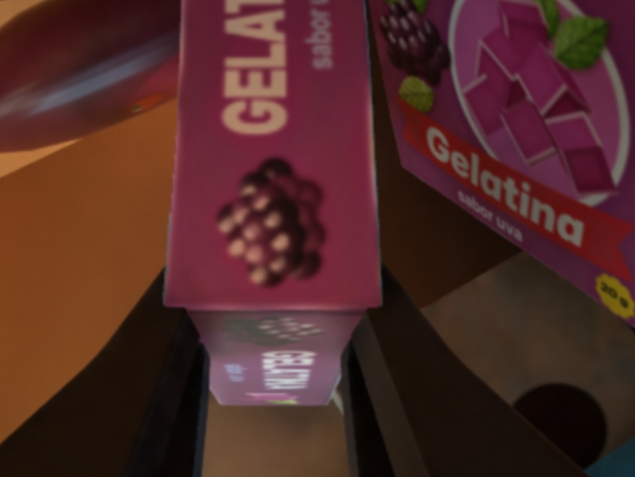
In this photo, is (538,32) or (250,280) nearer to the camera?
(250,280)

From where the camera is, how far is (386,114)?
26.0 cm

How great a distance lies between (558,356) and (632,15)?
4.13 inches

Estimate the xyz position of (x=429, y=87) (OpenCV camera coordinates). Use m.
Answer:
(0.027, -0.037, 0.165)

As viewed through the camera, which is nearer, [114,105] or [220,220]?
[220,220]

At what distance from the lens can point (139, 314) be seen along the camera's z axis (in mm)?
74

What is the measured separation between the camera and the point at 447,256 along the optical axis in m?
0.274

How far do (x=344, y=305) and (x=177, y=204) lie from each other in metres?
0.024

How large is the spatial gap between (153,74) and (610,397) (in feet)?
0.551

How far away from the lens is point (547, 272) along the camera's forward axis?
19.1 centimetres

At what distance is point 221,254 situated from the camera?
0.079 metres

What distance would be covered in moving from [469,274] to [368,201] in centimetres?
18.9

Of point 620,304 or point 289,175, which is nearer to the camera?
point 289,175

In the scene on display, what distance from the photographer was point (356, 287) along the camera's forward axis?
0.256ft

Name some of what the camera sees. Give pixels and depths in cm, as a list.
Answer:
- purple box [301,251]: 7.9 cm

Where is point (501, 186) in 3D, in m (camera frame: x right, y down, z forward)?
(0.043, -0.012, 0.158)

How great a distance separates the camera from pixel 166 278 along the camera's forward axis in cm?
7.7

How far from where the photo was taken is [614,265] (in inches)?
5.27
